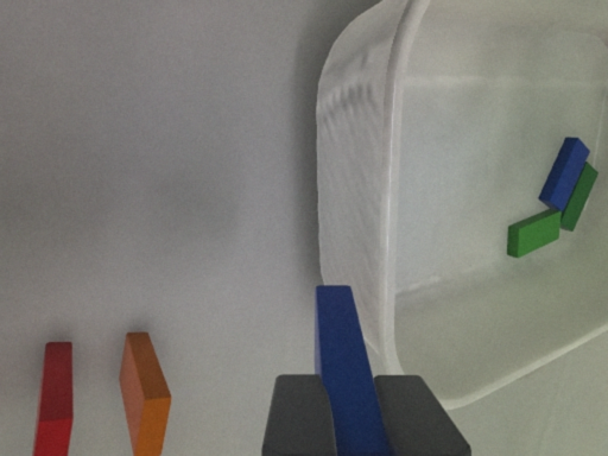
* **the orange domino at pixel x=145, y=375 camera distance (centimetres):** 12.3
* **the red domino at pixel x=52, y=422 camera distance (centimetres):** 10.2
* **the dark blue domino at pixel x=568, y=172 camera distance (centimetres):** 24.8
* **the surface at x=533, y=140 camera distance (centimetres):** 23.6
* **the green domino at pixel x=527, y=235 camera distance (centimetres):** 24.2
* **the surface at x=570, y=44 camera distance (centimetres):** 23.0
